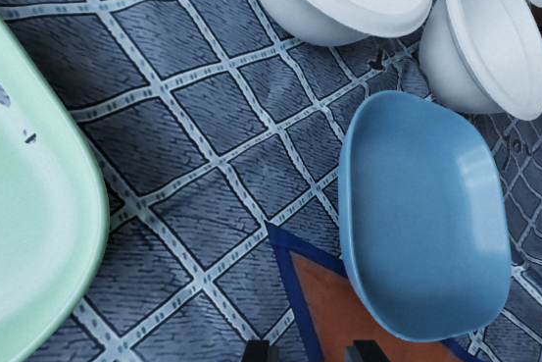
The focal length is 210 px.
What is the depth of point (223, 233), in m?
0.102
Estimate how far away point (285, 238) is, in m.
0.114
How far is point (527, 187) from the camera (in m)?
0.238
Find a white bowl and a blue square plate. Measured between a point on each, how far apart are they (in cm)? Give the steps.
White bowl: pixel (479, 68), depth ≈ 13.3 cm
Blue square plate: pixel (407, 169), depth ≈ 15.8 cm
Offset in the image plane ≈ 6.7 cm
Depth offset = 15.8 − 13.3 = 2.5 cm
Straight-line distance = √(offset in the image plane² + depth offset²) = √(6.7² + 2.5²) = 7.2 cm
